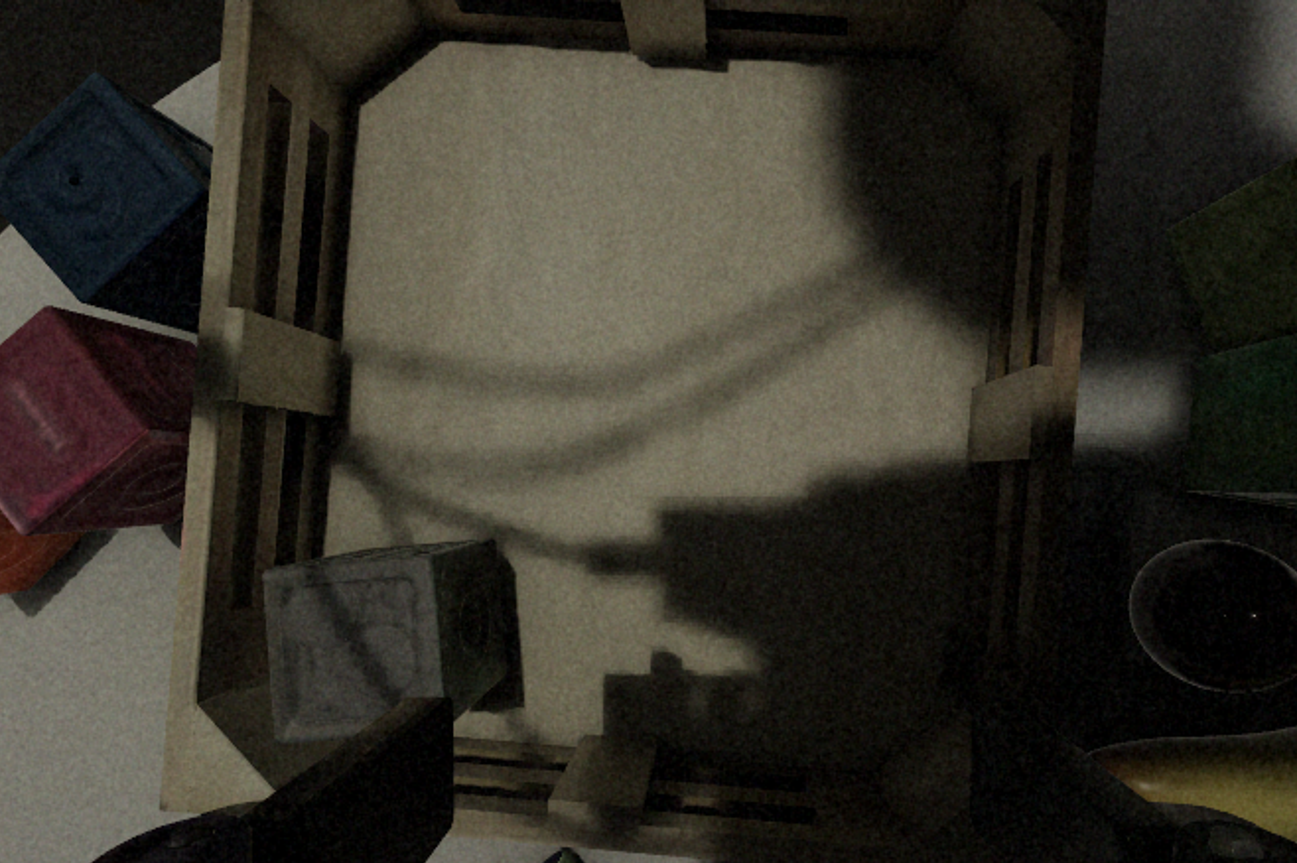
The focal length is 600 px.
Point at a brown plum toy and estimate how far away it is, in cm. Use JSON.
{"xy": [1236, 639], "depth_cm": 19.1}
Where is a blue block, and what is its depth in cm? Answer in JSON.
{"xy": [95, 168], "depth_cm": 19.1}
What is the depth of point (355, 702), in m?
0.183
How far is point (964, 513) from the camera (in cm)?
23.2
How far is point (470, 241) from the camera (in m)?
0.236
